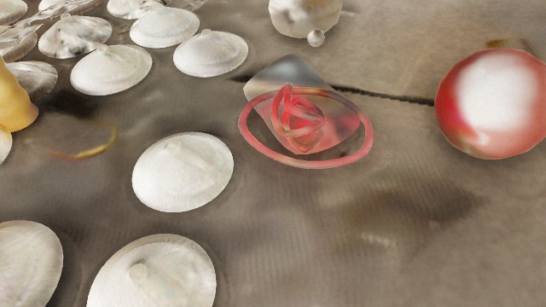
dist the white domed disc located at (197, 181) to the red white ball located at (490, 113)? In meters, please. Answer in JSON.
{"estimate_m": 0.073}
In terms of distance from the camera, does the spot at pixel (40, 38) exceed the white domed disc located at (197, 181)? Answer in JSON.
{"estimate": true}
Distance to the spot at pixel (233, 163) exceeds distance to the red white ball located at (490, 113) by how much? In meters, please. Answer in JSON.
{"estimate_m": 0.020}
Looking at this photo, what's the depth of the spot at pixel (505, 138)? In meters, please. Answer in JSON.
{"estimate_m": 0.091}
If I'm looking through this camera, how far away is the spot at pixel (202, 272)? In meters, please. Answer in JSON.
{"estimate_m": 0.087}
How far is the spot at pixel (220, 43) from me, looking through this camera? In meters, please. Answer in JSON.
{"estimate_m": 0.140}
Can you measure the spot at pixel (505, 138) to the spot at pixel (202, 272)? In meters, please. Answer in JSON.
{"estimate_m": 0.076}
